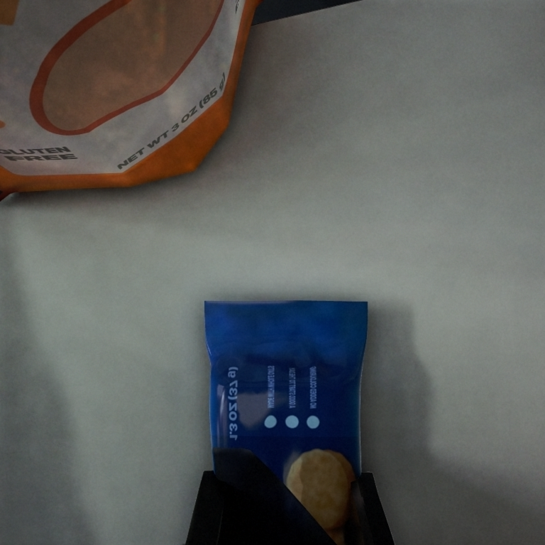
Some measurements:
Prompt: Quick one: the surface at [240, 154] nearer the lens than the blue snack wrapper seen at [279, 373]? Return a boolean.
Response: False

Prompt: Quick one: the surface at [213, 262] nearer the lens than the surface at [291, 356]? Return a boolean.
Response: False

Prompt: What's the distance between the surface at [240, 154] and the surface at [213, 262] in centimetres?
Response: Roughly 3.9 cm.

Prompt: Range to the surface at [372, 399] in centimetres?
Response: Roughly 15.9 cm.

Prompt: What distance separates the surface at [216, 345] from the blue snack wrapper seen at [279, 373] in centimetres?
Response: Roughly 2.2 cm.

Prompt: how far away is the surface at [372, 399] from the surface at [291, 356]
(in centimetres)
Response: Roughly 3.4 cm.

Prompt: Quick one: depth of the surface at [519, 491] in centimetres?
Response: Roughly 15.5 cm.

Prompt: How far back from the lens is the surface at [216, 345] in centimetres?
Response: Roughly 14.8 cm.

